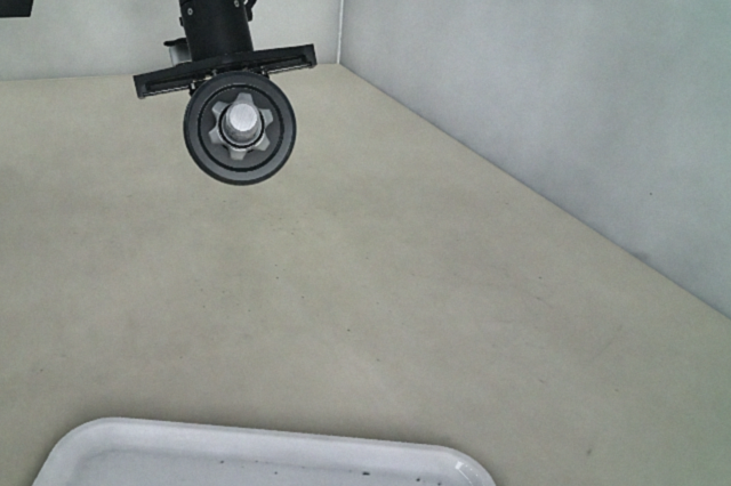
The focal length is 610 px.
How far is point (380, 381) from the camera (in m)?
0.447
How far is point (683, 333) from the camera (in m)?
0.503
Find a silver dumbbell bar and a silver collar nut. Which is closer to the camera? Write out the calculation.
Silver dumbbell bar: at (246, 122), depth: about 43.8 cm
Silver collar nut: at (259, 139), depth: about 48.7 cm
Comparison: 43.8 < 48.7
Closer to the camera: silver dumbbell bar
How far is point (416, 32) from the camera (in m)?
0.958
